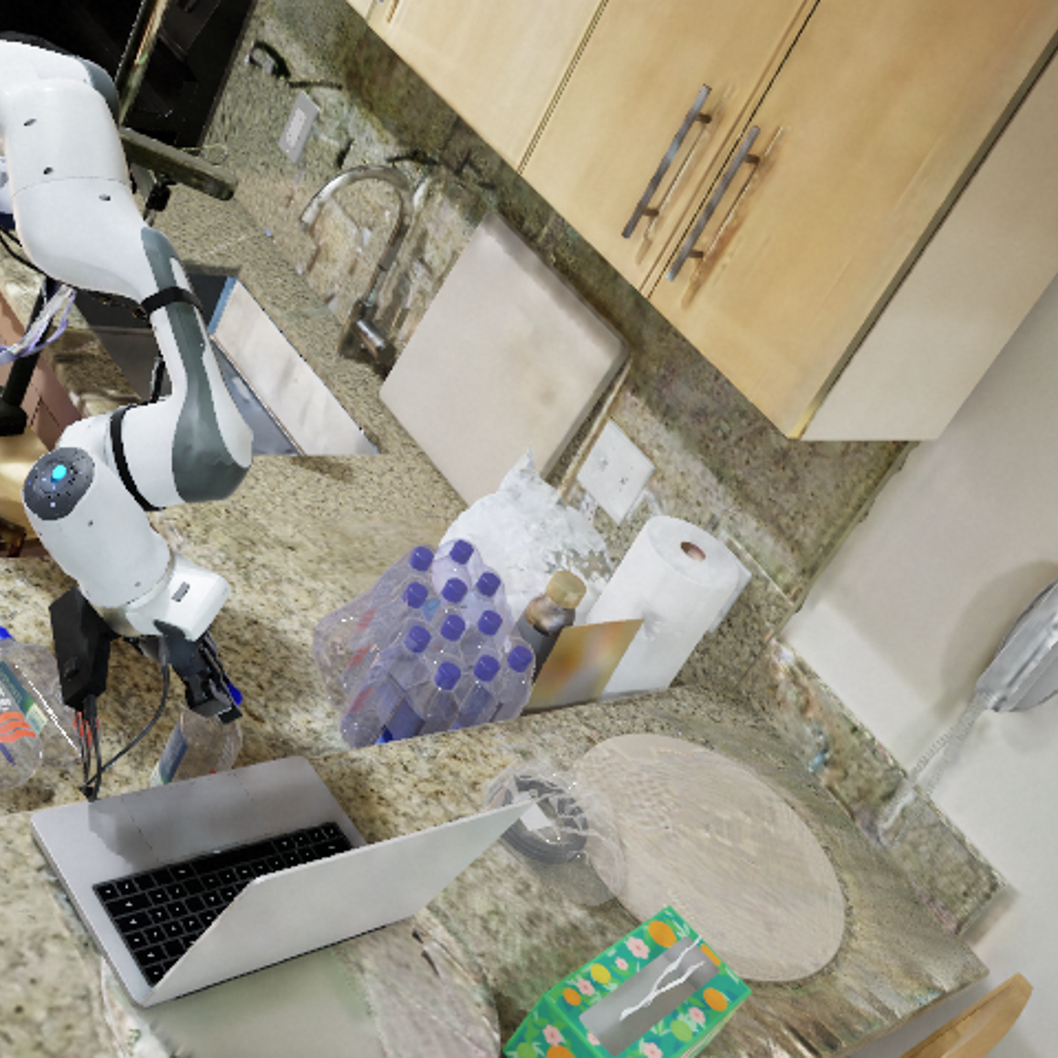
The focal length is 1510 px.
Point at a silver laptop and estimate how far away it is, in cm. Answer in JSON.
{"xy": [170, 902], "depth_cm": 137.8}
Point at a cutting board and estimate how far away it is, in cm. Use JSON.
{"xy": [501, 327], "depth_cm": 239.6}
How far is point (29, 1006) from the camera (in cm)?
124.9
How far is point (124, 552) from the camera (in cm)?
134.1
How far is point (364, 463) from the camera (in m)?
2.388
